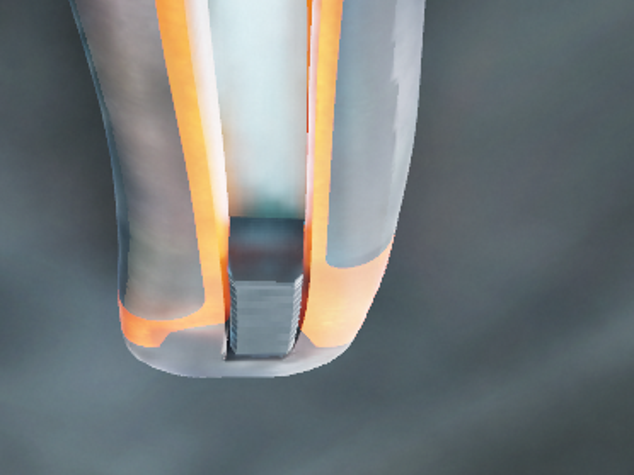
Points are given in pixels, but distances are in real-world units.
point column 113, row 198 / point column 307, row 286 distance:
4.2 cm
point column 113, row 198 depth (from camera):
18.4 cm
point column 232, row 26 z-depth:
11.6 cm
